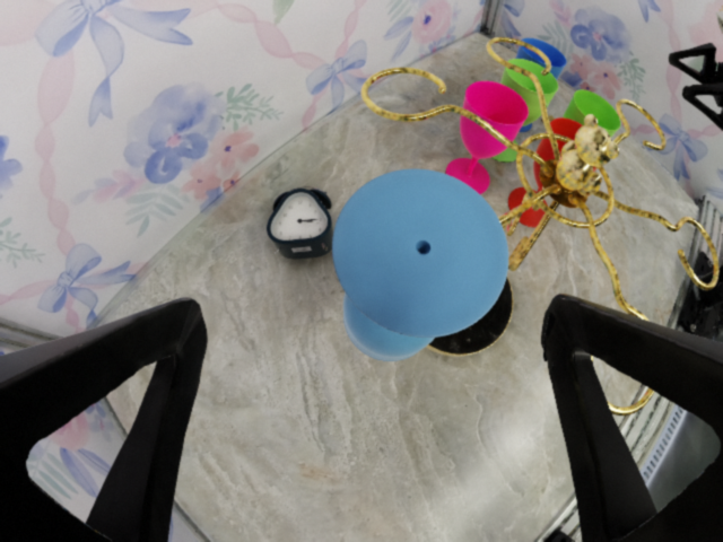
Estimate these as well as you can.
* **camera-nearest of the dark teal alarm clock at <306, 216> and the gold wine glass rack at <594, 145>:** gold wine glass rack
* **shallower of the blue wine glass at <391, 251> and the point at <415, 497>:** blue wine glass at <391, 251>
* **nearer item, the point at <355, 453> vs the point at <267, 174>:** point at <355, 453>
